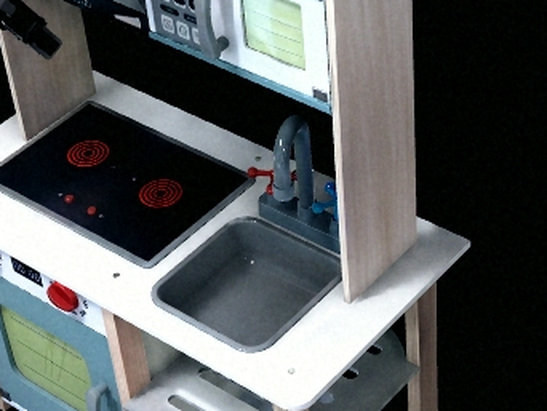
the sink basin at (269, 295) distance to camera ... 166 cm
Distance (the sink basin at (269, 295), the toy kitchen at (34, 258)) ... 27 cm
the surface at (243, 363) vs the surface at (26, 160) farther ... the surface at (26, 160)
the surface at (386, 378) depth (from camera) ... 171 cm
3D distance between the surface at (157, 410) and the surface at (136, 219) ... 22 cm
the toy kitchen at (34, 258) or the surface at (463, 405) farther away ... the surface at (463, 405)
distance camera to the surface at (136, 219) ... 169 cm
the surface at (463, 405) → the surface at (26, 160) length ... 65 cm
